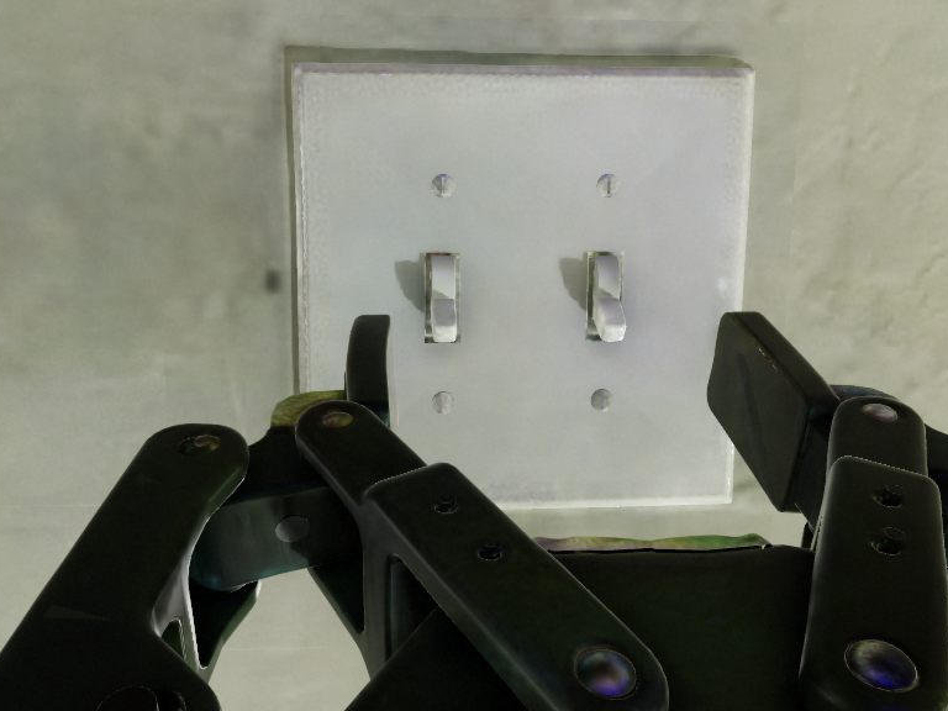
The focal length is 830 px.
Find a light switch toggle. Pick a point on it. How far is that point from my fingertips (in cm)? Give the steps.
Where the fingertips would meet: at (553, 341), depth ≈ 17.1 cm
Light switch toggle: at (607, 298), depth ≈ 23.0 cm
Forward = object depth - fingertip depth = 23.0 - 17.1 = 5.9 cm
Right of the fingertips ≈ 2.3 cm
Down from the fingertips ≈ -1.3 cm
Distance = √(forward² + right² + down²) = √(5.9² + 2.3² + (-1.3)²) = 6.5 cm
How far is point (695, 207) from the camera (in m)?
0.231
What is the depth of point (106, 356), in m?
0.231
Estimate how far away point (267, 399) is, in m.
0.236
